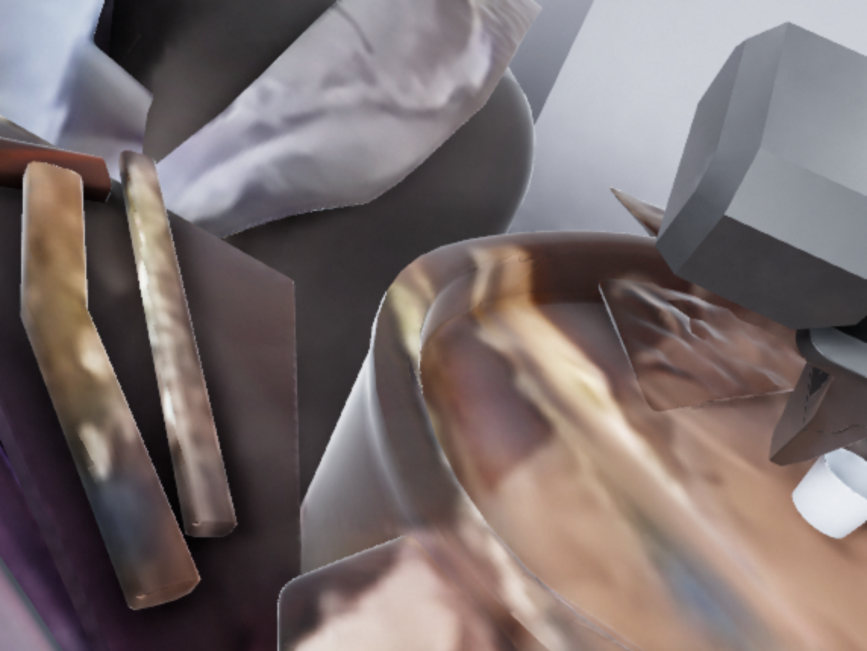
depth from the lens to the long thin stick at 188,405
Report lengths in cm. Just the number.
25.1

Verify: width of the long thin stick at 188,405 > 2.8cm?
Nope

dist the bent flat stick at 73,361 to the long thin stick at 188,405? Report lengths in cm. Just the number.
3.6

